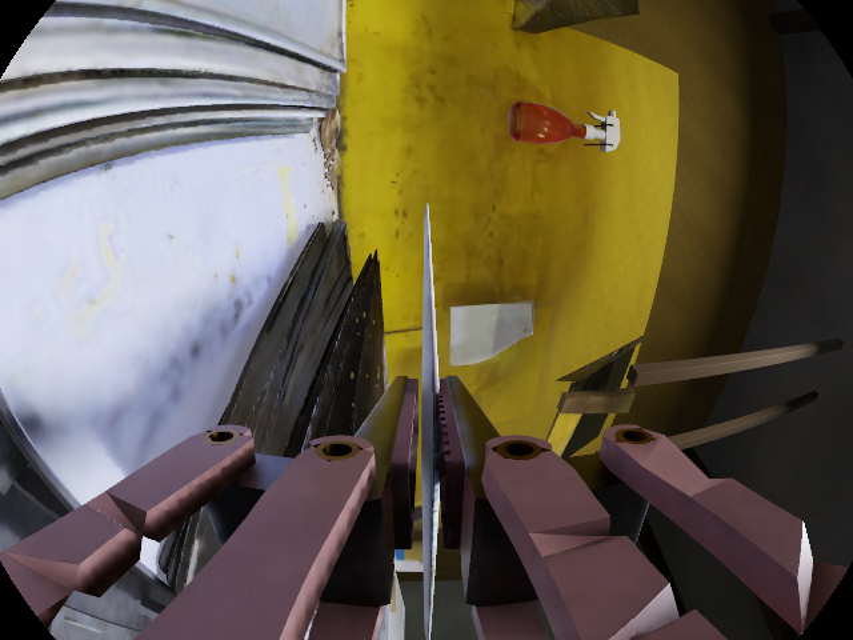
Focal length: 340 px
| the stained baking tray seen at (359, 414) distance from fingertips | 249 millimetres |
